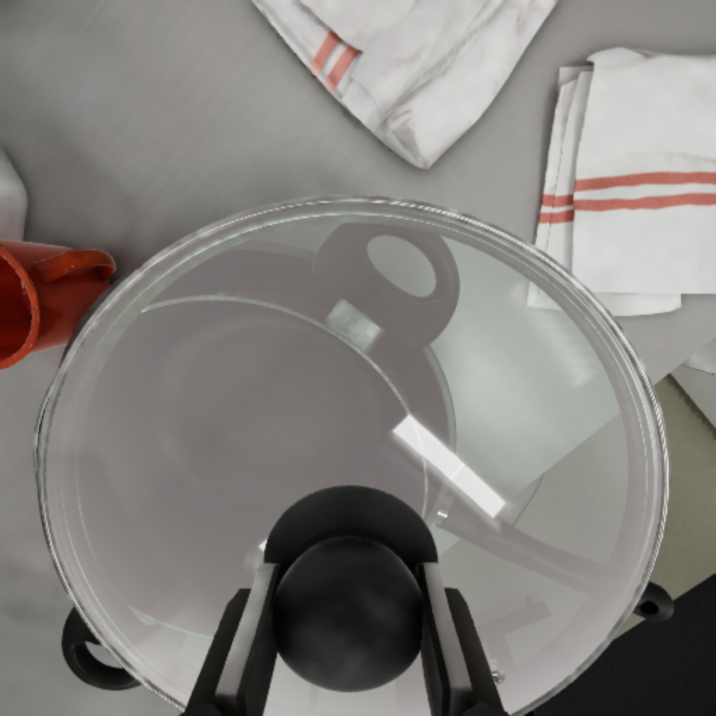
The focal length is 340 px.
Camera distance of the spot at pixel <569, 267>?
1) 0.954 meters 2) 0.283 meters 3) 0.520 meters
2)
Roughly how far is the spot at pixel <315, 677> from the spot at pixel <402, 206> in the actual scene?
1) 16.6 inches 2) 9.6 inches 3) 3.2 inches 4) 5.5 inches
4)
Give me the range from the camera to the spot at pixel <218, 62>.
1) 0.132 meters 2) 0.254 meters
2)
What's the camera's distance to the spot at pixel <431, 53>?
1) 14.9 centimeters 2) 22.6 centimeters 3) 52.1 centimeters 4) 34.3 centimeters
2)
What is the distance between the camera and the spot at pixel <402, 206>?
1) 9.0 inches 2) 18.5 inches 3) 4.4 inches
3)
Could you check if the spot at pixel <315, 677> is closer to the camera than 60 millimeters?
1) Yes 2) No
2)
